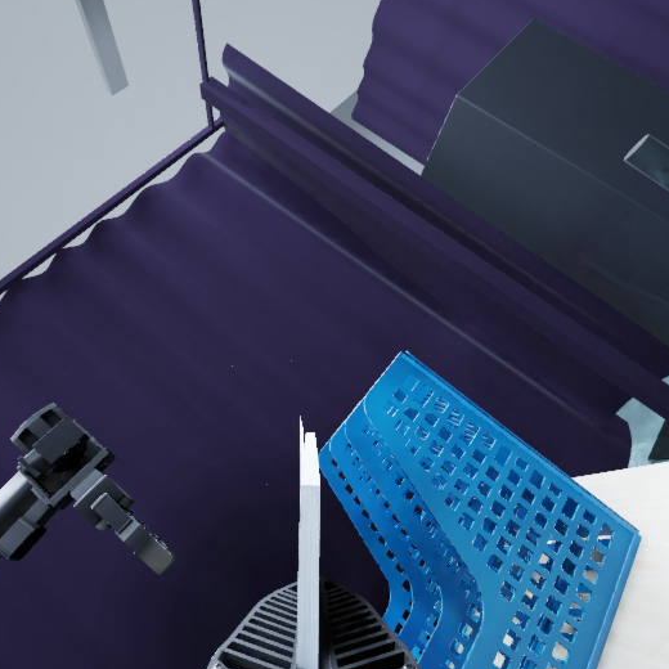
Q1. The point at column 50, row 453 nearer to the lens than the point at column 512, row 461? Write 1 for yes and 0 for no.
A1. 0

Q2. need distance the point at column 463, row 499 to the point at column 362, row 625
A2. 12.5 inches

Q3. How far back from the lens is the point at column 349, row 623?
A3. 5.5 inches

Q4. Which sits further from the lens, the point at column 34, row 526 or the point at column 463, row 499?
A4. The point at column 34, row 526

Q5. Which is further off, the point at column 629, row 494 or the point at column 362, row 625?
A5. The point at column 629, row 494

Q6. I'd like to know the distance between the point at column 629, row 494 and the point at column 349, row 623.
A6. 19.1 inches

